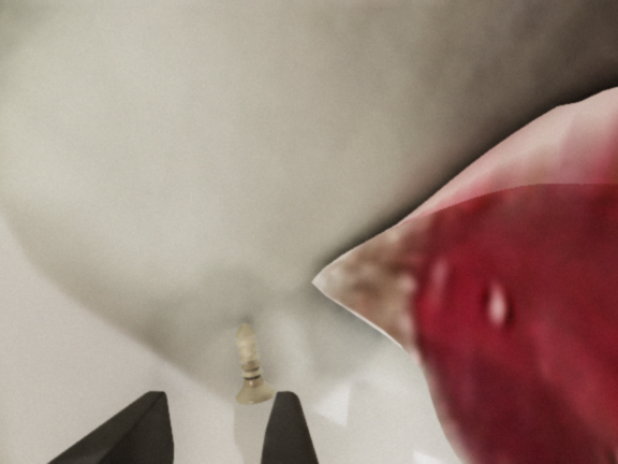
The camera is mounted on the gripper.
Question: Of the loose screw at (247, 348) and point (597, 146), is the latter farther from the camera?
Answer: no

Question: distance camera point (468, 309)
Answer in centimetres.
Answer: Around 10.7 centimetres.

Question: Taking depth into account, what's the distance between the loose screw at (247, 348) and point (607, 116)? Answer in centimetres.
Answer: Around 7.7 centimetres, point to point.

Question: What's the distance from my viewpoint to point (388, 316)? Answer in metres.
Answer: Looks like 0.119 metres.

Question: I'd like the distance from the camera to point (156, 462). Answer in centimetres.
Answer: Close to 10.2 centimetres.

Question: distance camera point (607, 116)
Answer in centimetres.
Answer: About 10.4 centimetres from the camera.

